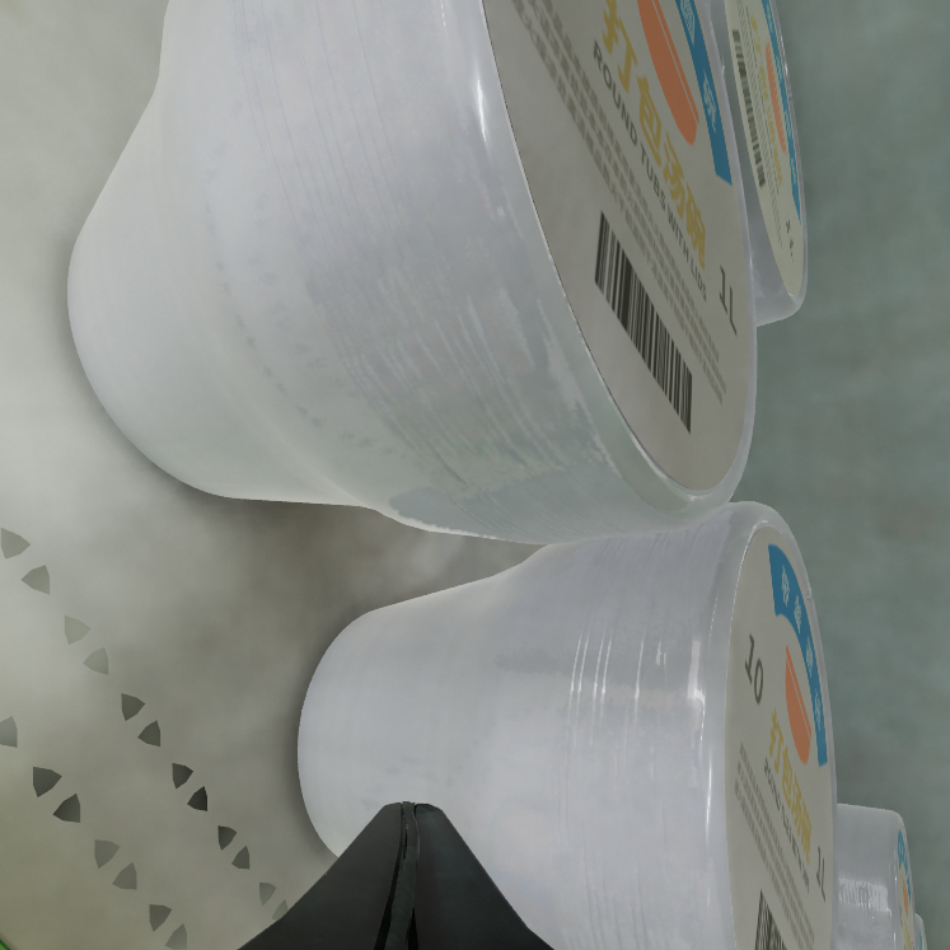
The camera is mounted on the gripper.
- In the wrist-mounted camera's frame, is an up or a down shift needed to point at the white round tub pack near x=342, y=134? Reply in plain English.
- The gripper should go up.
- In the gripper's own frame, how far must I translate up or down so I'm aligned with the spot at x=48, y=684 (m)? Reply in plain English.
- Move the gripper 0.013 m down.
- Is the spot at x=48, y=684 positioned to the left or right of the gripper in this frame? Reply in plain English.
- Left for the spot at x=48, y=684.
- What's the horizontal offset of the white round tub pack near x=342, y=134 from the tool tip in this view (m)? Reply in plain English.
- Around 0.007 m to the left.
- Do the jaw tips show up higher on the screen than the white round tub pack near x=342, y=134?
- No.
